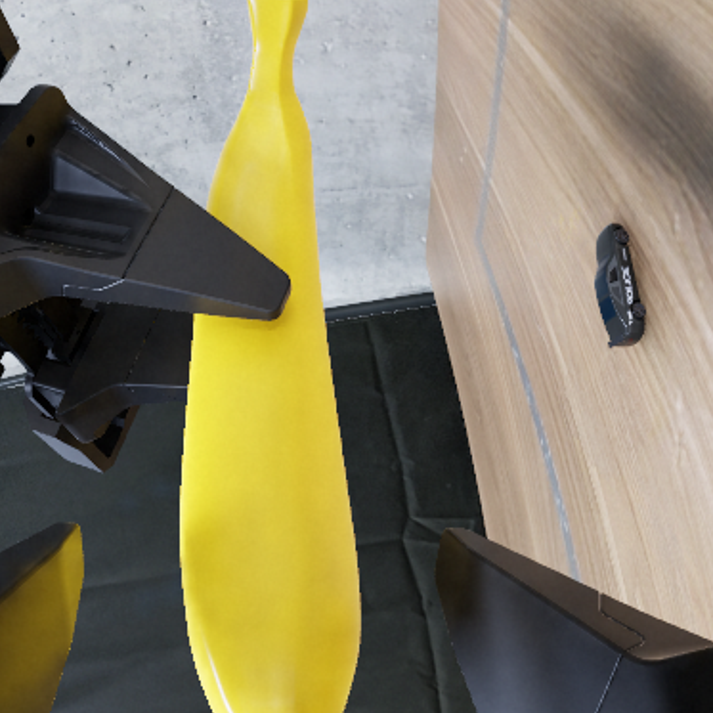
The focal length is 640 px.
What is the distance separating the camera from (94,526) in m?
0.792

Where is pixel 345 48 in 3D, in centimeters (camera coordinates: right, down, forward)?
(0.0, -38.2, 73.9)

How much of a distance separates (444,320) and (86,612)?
2.083ft

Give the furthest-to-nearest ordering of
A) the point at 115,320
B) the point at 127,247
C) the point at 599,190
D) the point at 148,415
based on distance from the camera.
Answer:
1. the point at 148,415
2. the point at 599,190
3. the point at 115,320
4. the point at 127,247

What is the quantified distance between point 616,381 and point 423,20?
21.15 inches

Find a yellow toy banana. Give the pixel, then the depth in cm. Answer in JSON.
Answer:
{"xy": [253, 601], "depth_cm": 8.8}

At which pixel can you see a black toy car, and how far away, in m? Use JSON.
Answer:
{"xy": [624, 318], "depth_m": 0.348}

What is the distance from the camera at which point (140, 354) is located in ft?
0.615

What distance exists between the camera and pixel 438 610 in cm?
71.6

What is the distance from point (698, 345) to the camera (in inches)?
11.67

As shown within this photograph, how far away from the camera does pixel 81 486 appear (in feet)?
2.748

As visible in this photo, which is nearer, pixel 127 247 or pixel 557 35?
pixel 127 247

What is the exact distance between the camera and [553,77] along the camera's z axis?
43.0 centimetres

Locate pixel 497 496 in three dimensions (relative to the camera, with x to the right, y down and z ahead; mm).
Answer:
(161, 150, 697)

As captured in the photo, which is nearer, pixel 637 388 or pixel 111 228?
pixel 111 228

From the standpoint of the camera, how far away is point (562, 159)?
442 mm

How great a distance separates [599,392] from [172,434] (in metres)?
0.646

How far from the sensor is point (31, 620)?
0.235ft

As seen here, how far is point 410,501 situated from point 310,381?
0.704m
